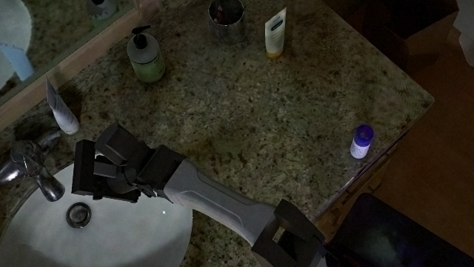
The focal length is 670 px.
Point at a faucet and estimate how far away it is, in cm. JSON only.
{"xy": [52, 194], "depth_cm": 130.7}
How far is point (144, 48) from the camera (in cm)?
139.2
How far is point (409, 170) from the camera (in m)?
2.280
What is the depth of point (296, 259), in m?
1.008
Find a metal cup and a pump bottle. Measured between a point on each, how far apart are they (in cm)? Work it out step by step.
Metal cup: pixel (231, 35), depth ~ 147.3 cm
Pump bottle: pixel (145, 65), depth ~ 141.5 cm
Difference in the image plane ~ 19.1 cm
Depth difference = 147.3 - 141.5 = 5.8 cm
Distance = sqrt(difference in the image plane**2 + depth difference**2) = sqrt(19.1**2 + 5.8**2) = 20.0 cm
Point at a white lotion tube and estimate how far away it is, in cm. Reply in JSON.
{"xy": [277, 31], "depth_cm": 143.8}
